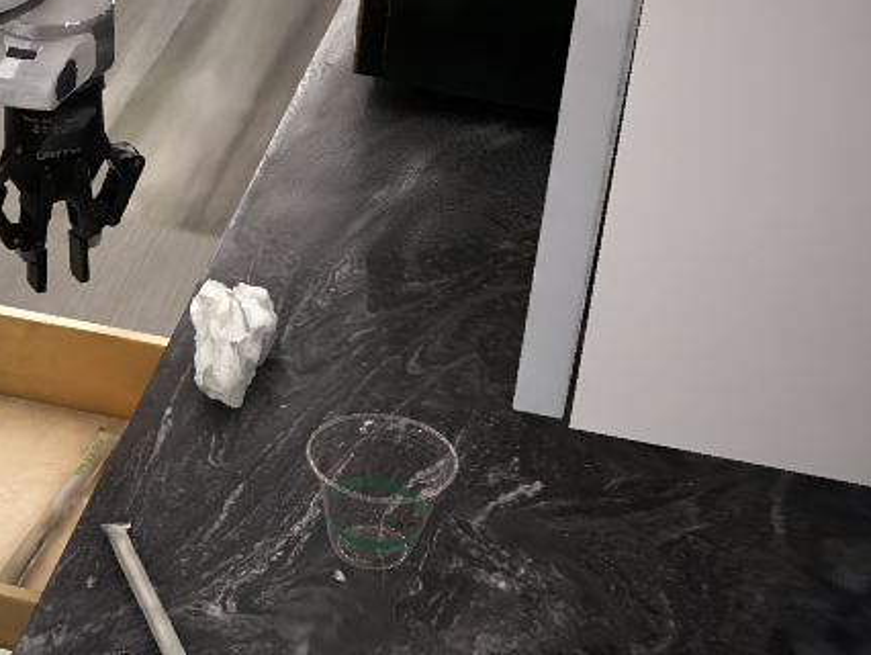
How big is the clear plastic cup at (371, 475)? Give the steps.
True size: about 9.7 cm
Opposite edges: (332, 544), (405, 417)
Size in pixels = sqrt((405 - 332)^2 + (544 - 417)^2) = 146 px
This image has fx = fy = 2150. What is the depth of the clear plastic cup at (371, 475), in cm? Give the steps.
Distance = focal length * true size / size in pixels = 2150 * 9.7 / 146 = 142.8 cm
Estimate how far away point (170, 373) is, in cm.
159.5
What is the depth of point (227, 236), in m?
1.78
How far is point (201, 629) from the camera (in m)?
1.35
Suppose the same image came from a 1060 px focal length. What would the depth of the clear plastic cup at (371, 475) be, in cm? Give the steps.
Distance = focal length * true size / size in pixels = 1060 * 9.7 / 146 = 70.4 cm
